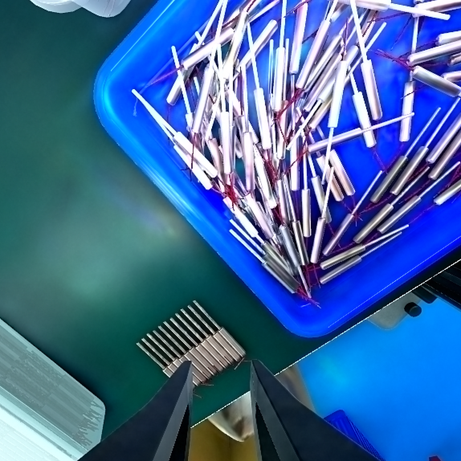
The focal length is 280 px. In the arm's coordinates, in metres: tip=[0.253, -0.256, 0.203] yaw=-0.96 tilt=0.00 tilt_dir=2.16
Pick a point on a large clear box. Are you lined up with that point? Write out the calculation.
Large clear box: at (21, 365)
Going straight down, the gripper lands at: (219, 259)
Offset right in the image ~ -0.162 m
Offset up in the image ~ -0.080 m
Image right, in the arm's axes = (cos(yaw), sin(yaw)) = (cos(-0.96), sin(-0.96)) = (0.574, -0.819)
Image up, in the arm's axes = (-sin(yaw), cos(yaw)) = (0.819, 0.574)
Move = offset right * image right + offset up * image up = -0.162 * (0.574, -0.819) + (-0.080) * (0.819, 0.574) = (-0.159, 0.087) m
New position = tip + move = (0.253, -0.256) + (-0.159, 0.087) = (0.094, -0.169) m
Length of the move = sqrt((-0.159)**2 + 0.087**2) = 0.181 m
Lined up (within 0.02 m)? 0.181 >= 0.02, so no
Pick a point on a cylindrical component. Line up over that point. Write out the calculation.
Cylindrical component: at (248, 138)
Going straight down, the gripper lands at: (219, 259)
Offset right in the image ~ 0.018 m
Offset up in the image ~ 0.091 m
Image right, in the arm's axes = (cos(yaw), sin(yaw)) = (cos(-0.96), sin(-0.96)) = (0.574, -0.819)
Image up, in the arm's axes = (-sin(yaw), cos(yaw)) = (0.819, 0.574)
Move = offset right * image right + offset up * image up = 0.018 * (0.574, -0.819) + 0.091 * (0.819, 0.574) = (0.085, 0.037) m
New position = tip + move = (0.253, -0.256) + (0.085, 0.037) = (0.338, -0.219) m
Length of the move = sqrt(0.085**2 + 0.037**2) = 0.093 m
Lined up before moving (within 0.02 m)? 0.093 >= 0.02, so no
